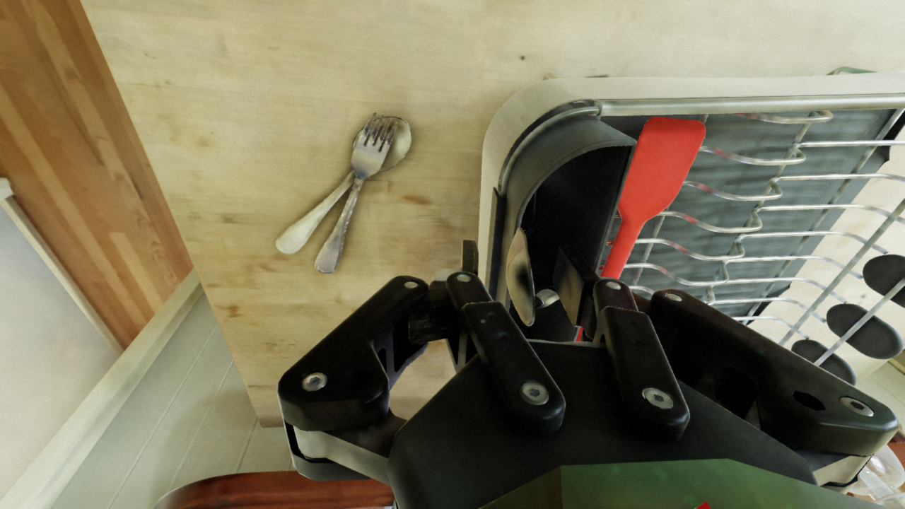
Along the approach vector, what's the offset from the TCP to the red spatula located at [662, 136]?
Answer: Roughly 126 mm ahead of the tips.
Along the approach vector, what's the offset from the TCP to the silver fork located at [370, 165]?
Answer: Roughly 160 mm ahead of the tips.
Along the approach vector, what's the offset from the TCP to the dish rack located at [861, 321]?
Answer: Roughly 120 mm ahead of the tips.
Along the approach vector, what's the offset from the TCP to the surface at [724, 231]?
Answer: Roughly 124 mm ahead of the tips.
